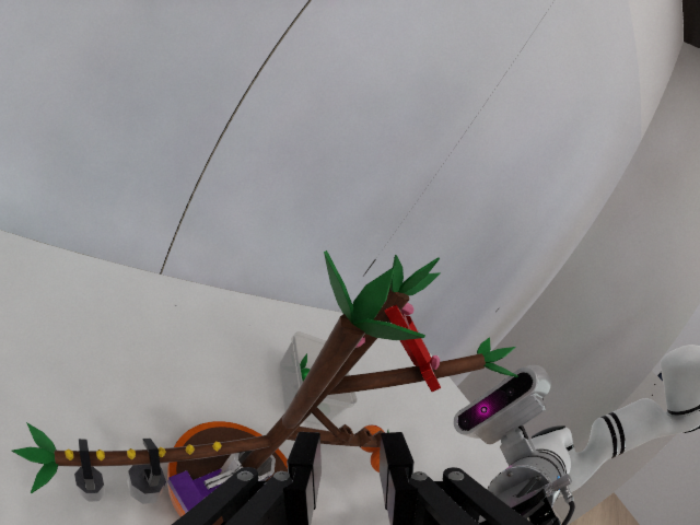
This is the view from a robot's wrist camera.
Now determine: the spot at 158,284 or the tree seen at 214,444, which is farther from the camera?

The spot at 158,284 is the farther one.

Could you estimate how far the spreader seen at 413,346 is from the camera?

Estimated at 186 mm.

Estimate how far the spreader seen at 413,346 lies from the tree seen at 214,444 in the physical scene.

They're about 147 mm apart.

